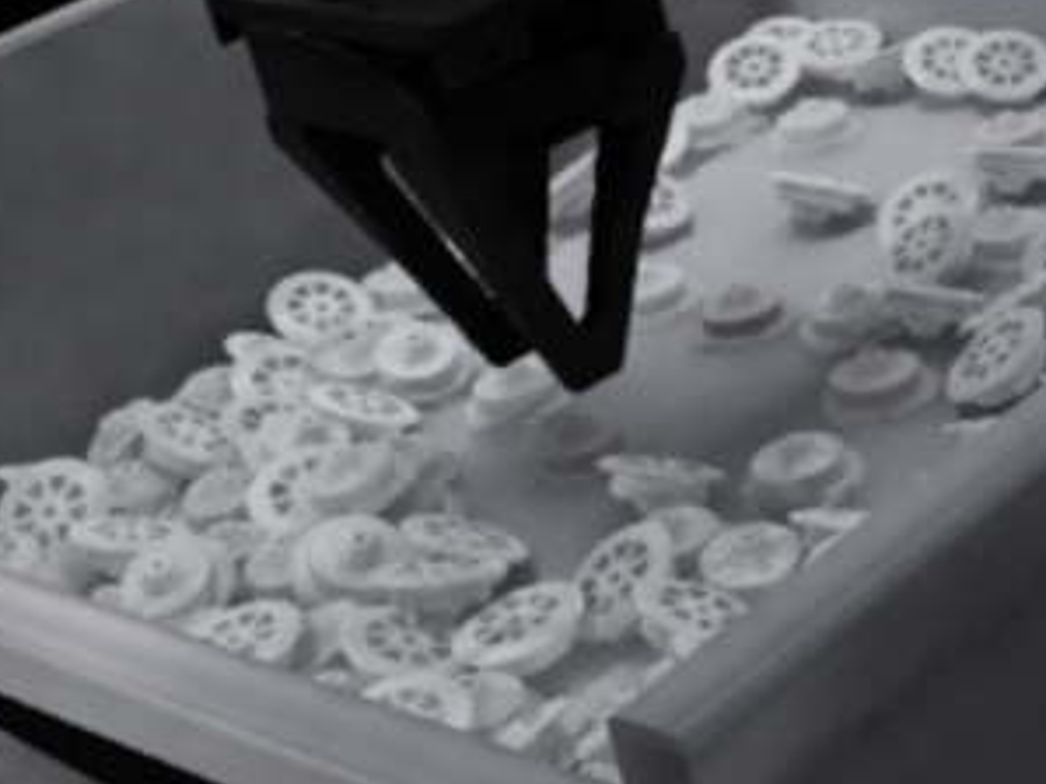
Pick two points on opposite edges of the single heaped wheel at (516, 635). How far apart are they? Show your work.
Real size ≈ 2.6 cm
Edges: (473, 664), (580, 593)
Apparent size = √((580 - 473)² + (664 - 593)²) = 128 px
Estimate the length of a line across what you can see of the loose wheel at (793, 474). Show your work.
Real size ≈ 2.5 cm
Edges: (749, 474), (863, 474)
Apparent size = 863 - 749 = 114 px
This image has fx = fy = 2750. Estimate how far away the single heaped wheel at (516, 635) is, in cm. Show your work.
Distance from the camera = focal length × real size / apparent size = 2750 × 2.6 / 128 = 55.9 cm
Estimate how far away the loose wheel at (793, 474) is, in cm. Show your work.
Distance from the camera = focal length × real size / apparent size = 2750 × 2.5 / 114 = 60.3 cm
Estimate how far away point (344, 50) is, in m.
0.571
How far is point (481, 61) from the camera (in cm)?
54.2
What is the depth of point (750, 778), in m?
0.317
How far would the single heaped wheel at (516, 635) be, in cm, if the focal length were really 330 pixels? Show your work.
Distance from the camera = focal length × real size / apparent size = 330 × 2.6 / 128 = 6.7 cm
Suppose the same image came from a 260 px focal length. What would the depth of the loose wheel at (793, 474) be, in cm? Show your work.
Distance from the camera = focal length × real size / apparent size = 260 × 2.5 / 114 = 5.7 cm
